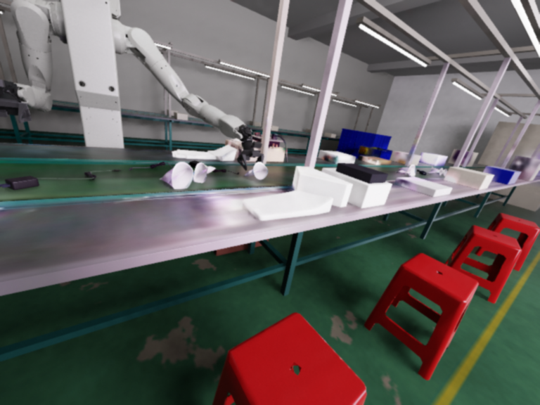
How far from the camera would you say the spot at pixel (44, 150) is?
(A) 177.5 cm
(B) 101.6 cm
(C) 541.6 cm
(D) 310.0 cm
(B) 101.6 cm
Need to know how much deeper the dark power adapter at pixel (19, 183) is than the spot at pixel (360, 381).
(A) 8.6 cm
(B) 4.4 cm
(A) 8.6 cm
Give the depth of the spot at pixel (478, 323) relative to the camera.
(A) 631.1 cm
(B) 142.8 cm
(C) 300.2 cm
(B) 142.8 cm
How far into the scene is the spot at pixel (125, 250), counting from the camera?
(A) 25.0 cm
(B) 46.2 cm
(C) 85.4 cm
(B) 46.2 cm
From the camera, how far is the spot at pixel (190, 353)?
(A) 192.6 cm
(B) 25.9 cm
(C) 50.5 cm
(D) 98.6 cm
(D) 98.6 cm
